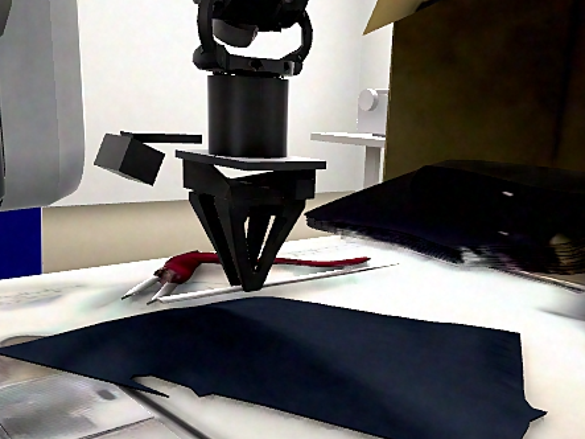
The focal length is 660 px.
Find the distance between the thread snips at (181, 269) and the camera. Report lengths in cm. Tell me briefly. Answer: Close to 53.5 cm.
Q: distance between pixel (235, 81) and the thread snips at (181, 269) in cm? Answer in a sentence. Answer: The distance is about 16.1 cm.
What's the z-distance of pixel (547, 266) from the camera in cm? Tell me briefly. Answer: Roughly 61.1 cm.
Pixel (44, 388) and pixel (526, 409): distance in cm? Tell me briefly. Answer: approx 24.3 cm
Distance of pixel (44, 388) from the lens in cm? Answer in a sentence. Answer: I'd estimate 33.5 cm.
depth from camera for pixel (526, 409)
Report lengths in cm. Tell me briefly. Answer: Roughly 31.2 cm from the viewpoint.
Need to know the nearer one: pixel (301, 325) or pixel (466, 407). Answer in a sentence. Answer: The closer one is pixel (466, 407).
